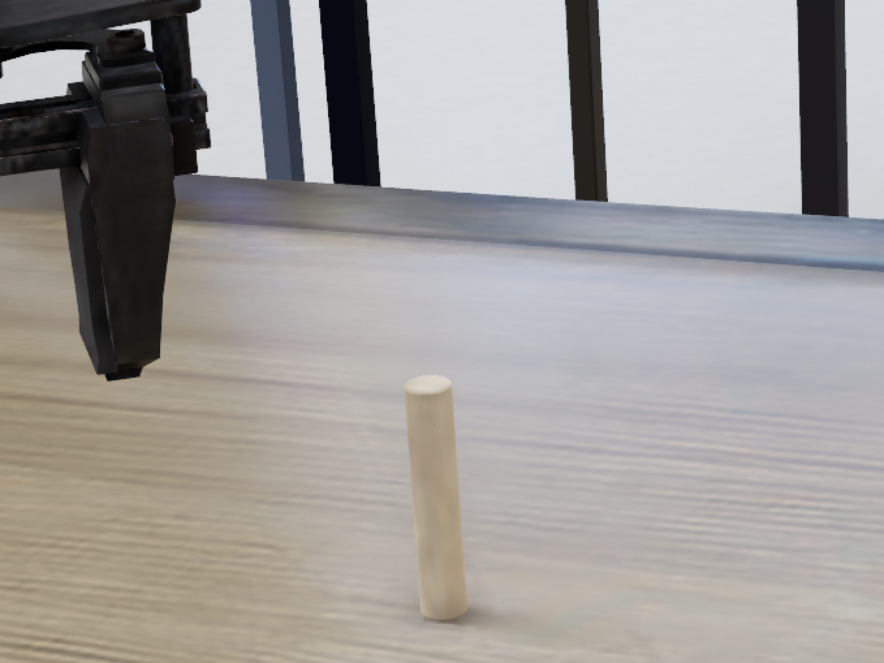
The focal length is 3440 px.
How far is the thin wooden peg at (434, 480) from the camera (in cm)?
68.8
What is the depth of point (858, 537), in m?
0.686
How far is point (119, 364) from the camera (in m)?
0.589
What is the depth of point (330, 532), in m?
0.712
